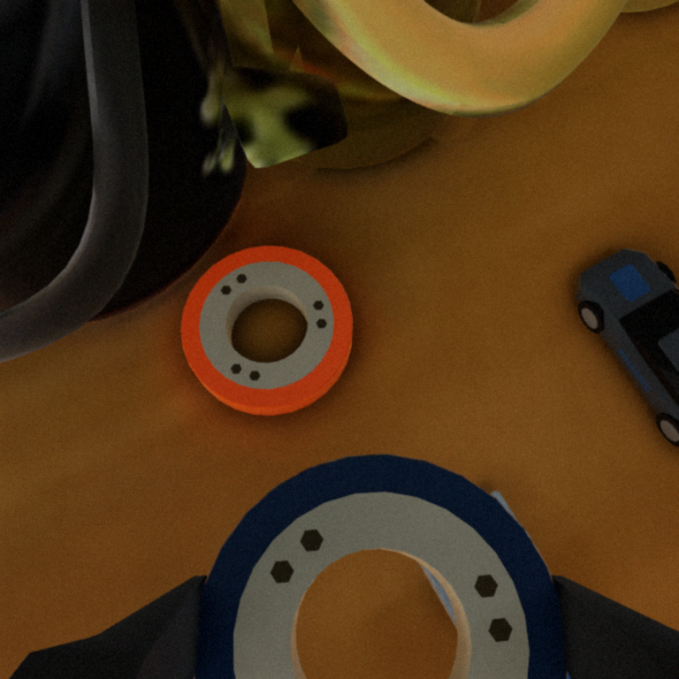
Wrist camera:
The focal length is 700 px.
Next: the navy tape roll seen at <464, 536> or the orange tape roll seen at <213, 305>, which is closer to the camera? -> the navy tape roll
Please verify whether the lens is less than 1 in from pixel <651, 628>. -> no
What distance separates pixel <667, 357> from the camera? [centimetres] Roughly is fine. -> 20 cm
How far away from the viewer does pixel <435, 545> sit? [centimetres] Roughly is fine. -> 10 cm
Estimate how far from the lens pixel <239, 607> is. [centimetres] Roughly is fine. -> 10 cm
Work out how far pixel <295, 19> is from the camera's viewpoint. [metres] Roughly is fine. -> 0.18 m
